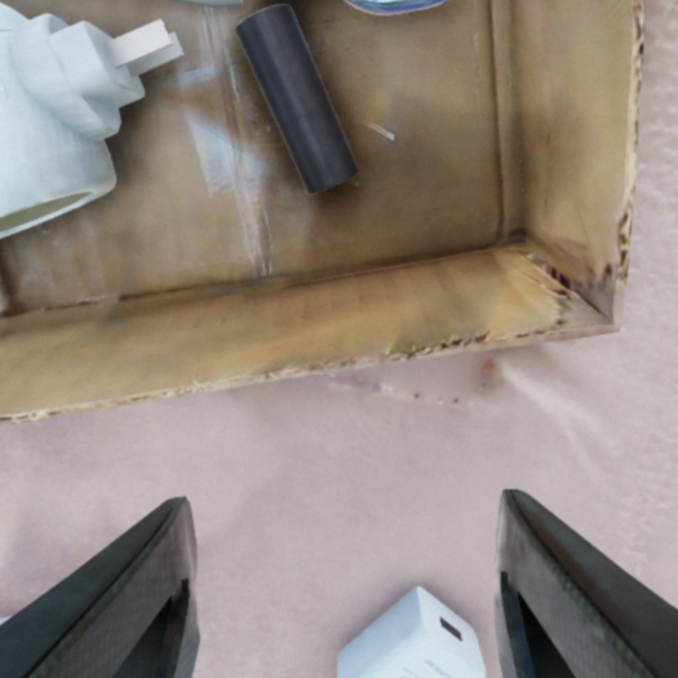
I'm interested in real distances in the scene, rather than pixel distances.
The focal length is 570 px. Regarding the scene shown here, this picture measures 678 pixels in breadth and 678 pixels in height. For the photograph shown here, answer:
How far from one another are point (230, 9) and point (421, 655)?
0.767ft

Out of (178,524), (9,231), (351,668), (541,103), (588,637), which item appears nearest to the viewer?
(588,637)

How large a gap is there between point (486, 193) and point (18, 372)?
151 mm

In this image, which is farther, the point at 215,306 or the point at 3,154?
the point at 215,306

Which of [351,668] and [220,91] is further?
[351,668]

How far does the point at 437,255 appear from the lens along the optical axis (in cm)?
19.0

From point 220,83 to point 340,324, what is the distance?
8.6cm

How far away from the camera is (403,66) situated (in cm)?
17.0

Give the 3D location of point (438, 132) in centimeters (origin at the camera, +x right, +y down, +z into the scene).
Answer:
(3.2, -6.7, 17.7)

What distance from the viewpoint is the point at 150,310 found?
19.6 centimetres

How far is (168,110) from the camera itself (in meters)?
0.175

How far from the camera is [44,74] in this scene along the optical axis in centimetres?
13.7

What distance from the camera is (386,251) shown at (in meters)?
0.190

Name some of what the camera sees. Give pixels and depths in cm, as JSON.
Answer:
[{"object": "black cylinder", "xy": [308, 96], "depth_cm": 15.7}, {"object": "white phone charger", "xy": [435, 672], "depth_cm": 22.4}]

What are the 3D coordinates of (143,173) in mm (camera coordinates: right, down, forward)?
(-62, -53, 182)

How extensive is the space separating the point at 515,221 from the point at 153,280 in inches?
4.89

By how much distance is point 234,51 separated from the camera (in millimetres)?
169

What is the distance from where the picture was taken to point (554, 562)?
6.9 centimetres
